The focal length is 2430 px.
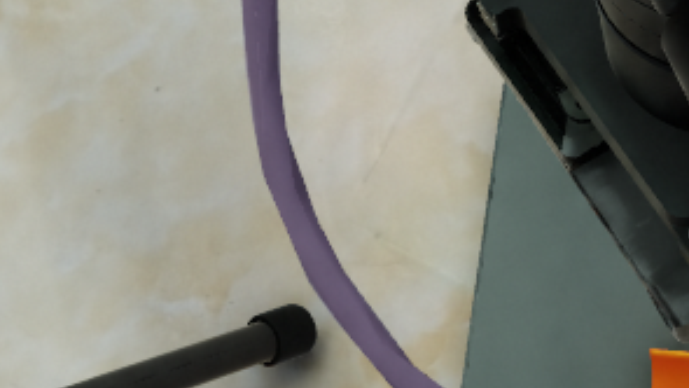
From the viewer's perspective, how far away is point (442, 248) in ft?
2.62

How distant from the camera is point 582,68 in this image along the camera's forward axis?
1.822 feet

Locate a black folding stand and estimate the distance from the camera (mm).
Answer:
(286, 335), 783 mm

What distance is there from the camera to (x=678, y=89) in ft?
1.72

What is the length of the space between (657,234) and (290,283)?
268 mm

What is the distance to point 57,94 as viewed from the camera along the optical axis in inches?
33.74

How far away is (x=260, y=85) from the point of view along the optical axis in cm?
45.6

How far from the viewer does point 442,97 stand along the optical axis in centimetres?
81.3

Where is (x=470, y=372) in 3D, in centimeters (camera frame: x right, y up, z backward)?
(4.0, -5.7, -76.8)

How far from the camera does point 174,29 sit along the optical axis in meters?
0.85

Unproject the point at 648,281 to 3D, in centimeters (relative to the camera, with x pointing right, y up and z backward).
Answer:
(7.0, -2.0, -55.5)

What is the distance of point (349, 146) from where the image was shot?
0.82 m
